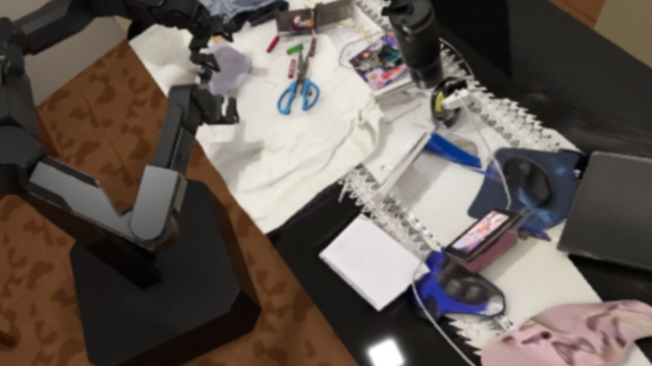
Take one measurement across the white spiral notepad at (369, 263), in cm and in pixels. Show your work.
Actual size ≈ 14.7 cm
Opposite edges: (350, 286), (393, 238)
Apparent size = sqrt((393 - 350)^2 + (286 - 238)^2) = 64 px
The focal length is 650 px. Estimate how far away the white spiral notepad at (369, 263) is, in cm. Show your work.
Depth = focal length * actual size / apparent size = 650 * 14.7 / 64 = 149.3 cm
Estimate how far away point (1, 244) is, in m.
3.028
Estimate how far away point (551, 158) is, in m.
1.427
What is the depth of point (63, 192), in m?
1.428
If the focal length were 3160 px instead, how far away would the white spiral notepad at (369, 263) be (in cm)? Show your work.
Depth = focal length * actual size / apparent size = 3160 * 14.7 / 64 = 725.8 cm
